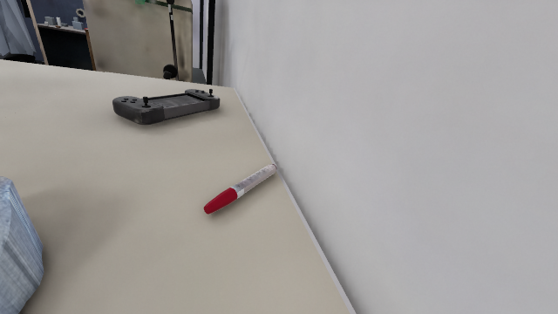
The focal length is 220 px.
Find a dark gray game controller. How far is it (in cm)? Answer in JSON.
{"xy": [200, 98], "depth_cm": 51.9}
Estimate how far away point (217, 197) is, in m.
0.243
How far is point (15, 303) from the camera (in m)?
0.136
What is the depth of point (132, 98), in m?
0.416
